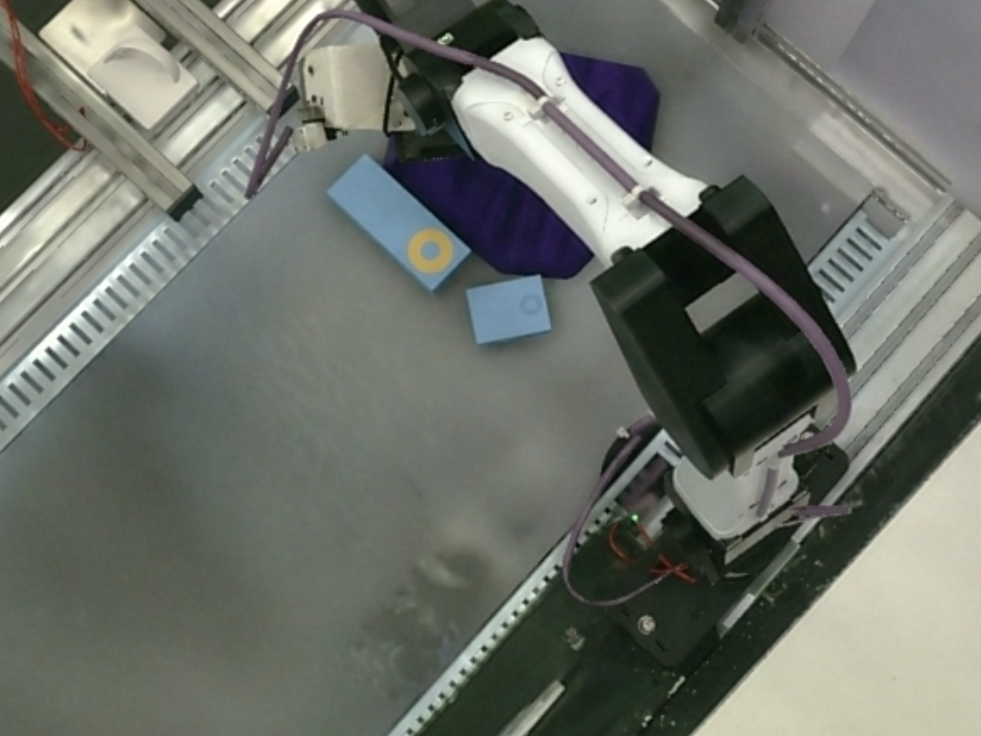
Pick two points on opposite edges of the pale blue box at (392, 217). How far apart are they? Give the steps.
Physical size ≈ 11.2 cm
Edge pixels: (344, 173), (454, 274)
Apparent size = √((454 − 344)² + (274 − 173)²) = 149 px
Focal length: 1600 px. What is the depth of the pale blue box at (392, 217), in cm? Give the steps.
Depth = focal length × physical size ÷ apparent size = 1600 × 11.2 ÷ 149 = 120.3 cm
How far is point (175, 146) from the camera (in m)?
1.22
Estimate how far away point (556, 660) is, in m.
1.13
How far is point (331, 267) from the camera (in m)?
1.19
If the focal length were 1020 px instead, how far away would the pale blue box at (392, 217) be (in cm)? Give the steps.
Depth = focal length × physical size ÷ apparent size = 1020 × 11.2 ÷ 149 = 76.7 cm
